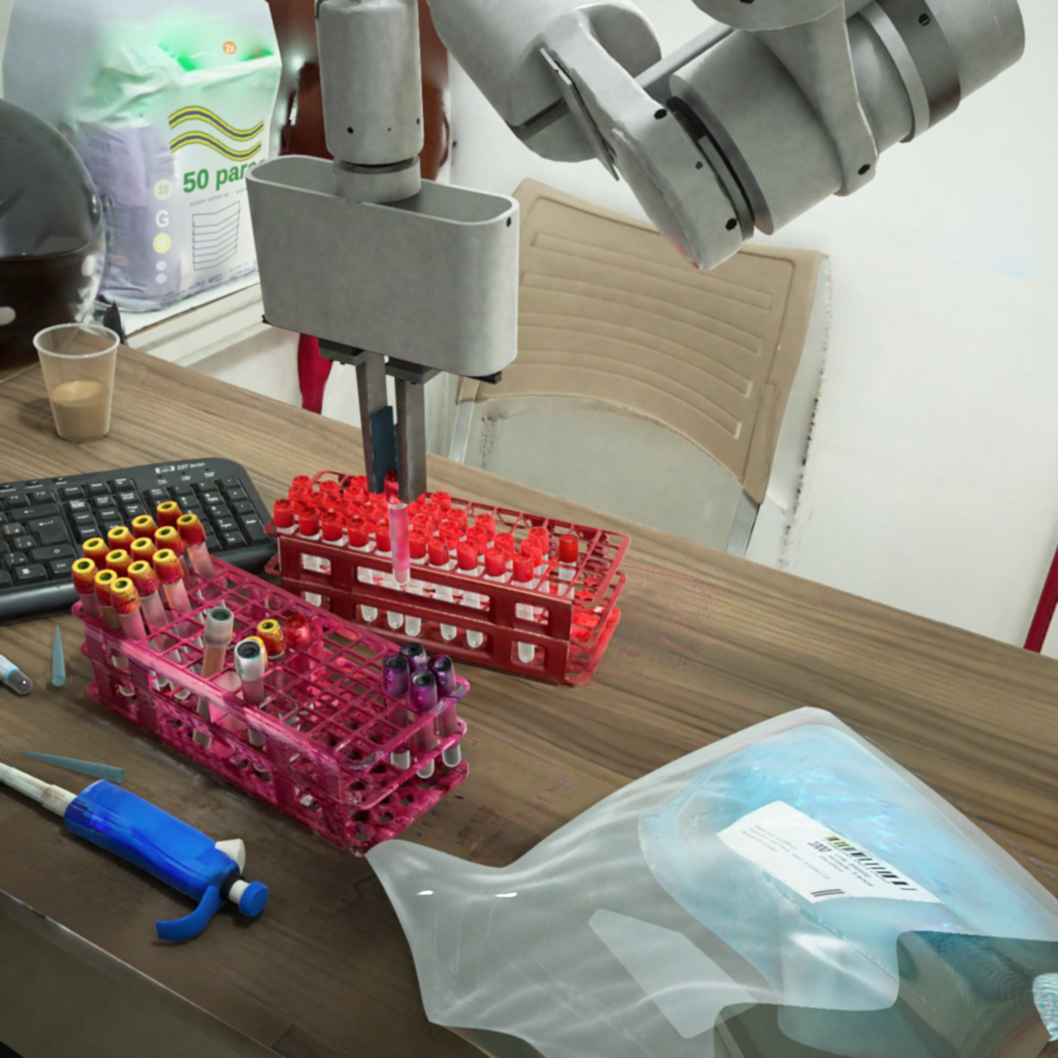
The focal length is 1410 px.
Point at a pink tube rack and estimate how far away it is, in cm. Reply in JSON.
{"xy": [335, 786], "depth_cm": 79.7}
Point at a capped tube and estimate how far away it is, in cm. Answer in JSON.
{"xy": [198, 554], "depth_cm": 92.9}
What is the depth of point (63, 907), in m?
0.768
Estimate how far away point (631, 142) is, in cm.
50.3
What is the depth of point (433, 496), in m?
1.018
